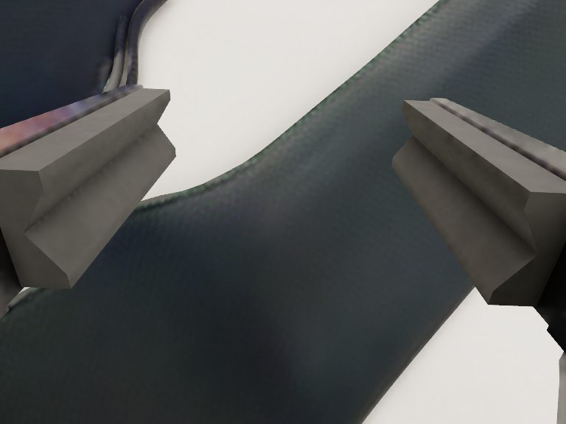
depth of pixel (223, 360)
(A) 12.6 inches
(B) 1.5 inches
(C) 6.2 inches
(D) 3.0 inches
C
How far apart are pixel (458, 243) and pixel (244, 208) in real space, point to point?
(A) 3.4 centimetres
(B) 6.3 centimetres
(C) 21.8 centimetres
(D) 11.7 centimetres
D
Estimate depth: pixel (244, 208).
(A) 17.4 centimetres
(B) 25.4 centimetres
A
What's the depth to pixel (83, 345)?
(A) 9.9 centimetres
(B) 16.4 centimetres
B
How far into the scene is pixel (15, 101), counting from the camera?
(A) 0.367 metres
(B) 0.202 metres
B
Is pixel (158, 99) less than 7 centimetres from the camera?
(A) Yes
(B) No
B
